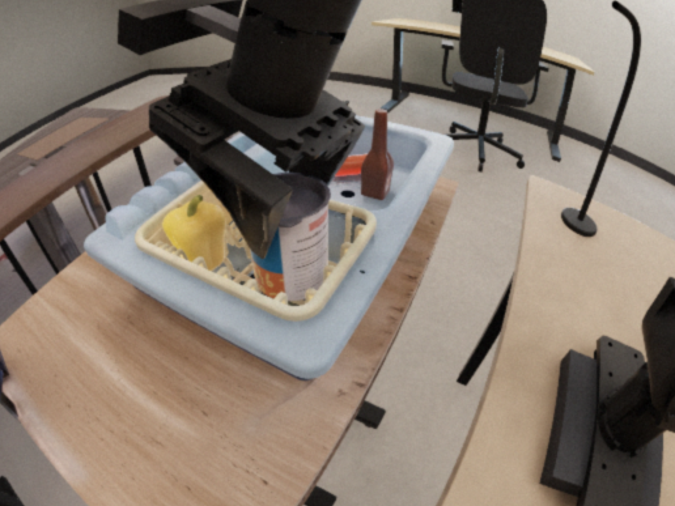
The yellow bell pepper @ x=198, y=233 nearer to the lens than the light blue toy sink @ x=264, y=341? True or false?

False.

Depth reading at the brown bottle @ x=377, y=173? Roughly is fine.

41 centimeters.

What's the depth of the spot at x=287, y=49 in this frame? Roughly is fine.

16 centimeters.

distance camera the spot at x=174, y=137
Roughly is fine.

19 centimeters.

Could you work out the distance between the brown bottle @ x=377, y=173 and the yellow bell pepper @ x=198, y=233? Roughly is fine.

23 centimeters.

